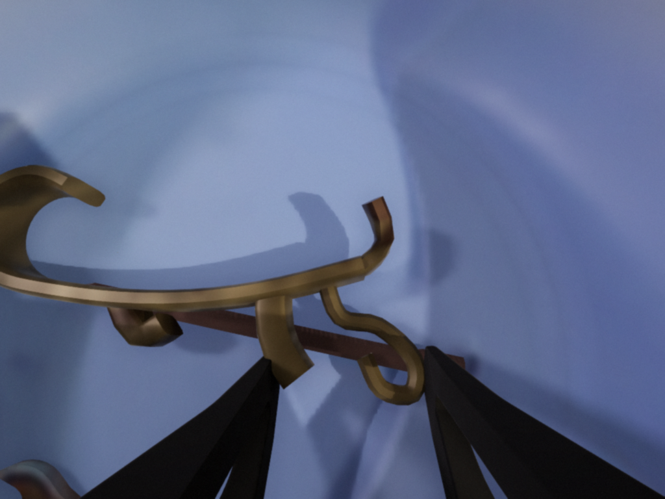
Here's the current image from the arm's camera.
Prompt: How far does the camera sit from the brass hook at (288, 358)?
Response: Estimated at 10.1 cm.

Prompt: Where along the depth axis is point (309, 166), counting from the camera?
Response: The depth is 13.7 cm.

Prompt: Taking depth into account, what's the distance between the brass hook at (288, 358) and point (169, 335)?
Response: 4.0 cm or so.

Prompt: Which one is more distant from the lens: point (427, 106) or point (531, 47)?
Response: The farther one is point (427, 106).

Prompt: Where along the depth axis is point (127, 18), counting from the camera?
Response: Roughly 12.7 cm from the viewpoint.

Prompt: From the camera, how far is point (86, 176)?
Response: Close to 14.1 cm.

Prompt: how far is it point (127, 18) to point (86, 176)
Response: 6.3 cm or so.

